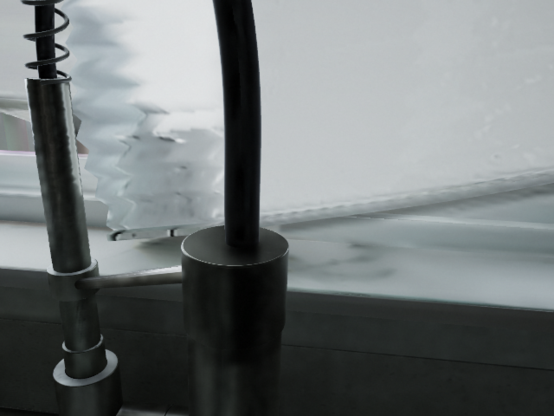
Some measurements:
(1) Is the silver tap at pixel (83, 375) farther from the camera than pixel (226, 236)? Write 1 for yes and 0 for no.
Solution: 1
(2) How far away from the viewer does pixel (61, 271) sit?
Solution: around 31.8cm
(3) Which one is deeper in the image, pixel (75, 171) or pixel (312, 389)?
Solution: pixel (312, 389)
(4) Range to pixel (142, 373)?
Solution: around 43.8cm
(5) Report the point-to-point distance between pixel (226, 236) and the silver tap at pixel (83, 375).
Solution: around 26.8cm
